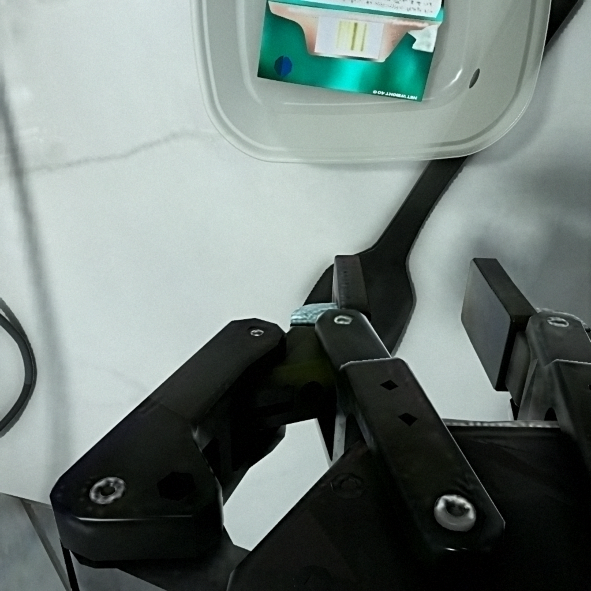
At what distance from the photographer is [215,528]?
0.263ft

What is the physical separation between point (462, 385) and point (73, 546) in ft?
1.22

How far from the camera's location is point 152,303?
39.4 centimetres

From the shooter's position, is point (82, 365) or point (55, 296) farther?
point (82, 365)

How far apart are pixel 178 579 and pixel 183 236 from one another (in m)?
0.31

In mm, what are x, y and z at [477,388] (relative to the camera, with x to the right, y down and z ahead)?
(133, 68, 418)

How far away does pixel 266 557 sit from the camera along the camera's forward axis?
0.07 metres

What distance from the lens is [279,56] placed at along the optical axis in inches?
11.96

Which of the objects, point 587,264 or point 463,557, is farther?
point 587,264

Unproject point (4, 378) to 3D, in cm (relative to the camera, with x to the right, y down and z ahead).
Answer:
(-21.8, 6.2, 42.9)

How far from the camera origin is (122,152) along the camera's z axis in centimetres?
34.5

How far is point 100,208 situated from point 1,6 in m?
0.12

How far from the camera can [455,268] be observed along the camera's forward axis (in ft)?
1.23

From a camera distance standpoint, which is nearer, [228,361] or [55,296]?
[228,361]

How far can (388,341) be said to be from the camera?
387mm

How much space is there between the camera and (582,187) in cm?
34.5

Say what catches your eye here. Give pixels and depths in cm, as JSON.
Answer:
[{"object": "power cord", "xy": [23, 351], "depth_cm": 40.9}]

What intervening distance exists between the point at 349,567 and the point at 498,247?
1.066 feet
